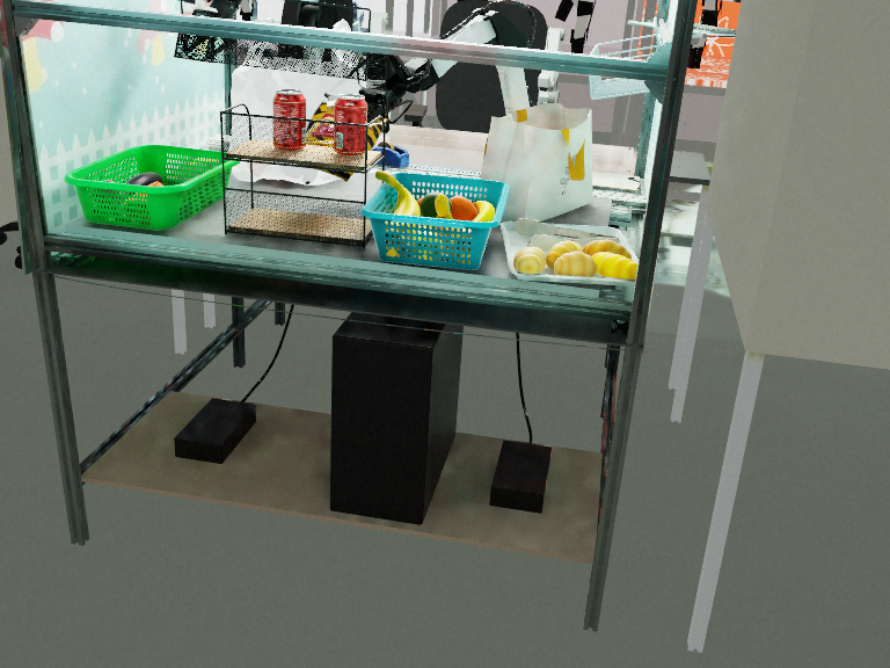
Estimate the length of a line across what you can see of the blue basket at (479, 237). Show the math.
Physical size: about 25.2 cm
Opposite edges: (361, 213), (495, 226)
Size in pixels = sqrt((495 - 361)^2 + (226 - 213)^2) = 135 px
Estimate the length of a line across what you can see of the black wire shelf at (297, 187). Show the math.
Physical size: about 24.5 cm
Opposite edges: (293, 239), (304, 119)
Size in pixels = sqrt((304 - 293)^2 + (239 - 119)^2) = 121 px
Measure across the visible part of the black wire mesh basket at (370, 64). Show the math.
Physical size: about 39.2 cm
Opposite edges: (175, 47), (386, 69)
Size in pixels = sqrt((386 - 175)^2 + (69 - 47)^2) = 212 px
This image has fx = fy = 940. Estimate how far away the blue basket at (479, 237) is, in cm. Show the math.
Depth = focal length * physical size / size in pixels = 940 * 25.2 / 135 = 175.5 cm
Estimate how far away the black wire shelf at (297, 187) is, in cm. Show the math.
Depth = focal length * physical size / size in pixels = 940 * 24.5 / 121 = 190.3 cm
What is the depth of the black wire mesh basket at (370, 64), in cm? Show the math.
Depth = focal length * physical size / size in pixels = 940 * 39.2 / 212 = 173.8 cm
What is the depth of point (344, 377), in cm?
194.1
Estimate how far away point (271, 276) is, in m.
1.841
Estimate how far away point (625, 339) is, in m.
1.765
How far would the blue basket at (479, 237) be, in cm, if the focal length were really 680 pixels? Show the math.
Depth = focal length * physical size / size in pixels = 680 * 25.2 / 135 = 126.9 cm
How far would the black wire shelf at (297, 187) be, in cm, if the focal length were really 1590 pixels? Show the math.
Depth = focal length * physical size / size in pixels = 1590 * 24.5 / 121 = 321.9 cm
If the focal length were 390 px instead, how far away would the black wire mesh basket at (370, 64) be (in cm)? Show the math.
Depth = focal length * physical size / size in pixels = 390 * 39.2 / 212 = 72.1 cm
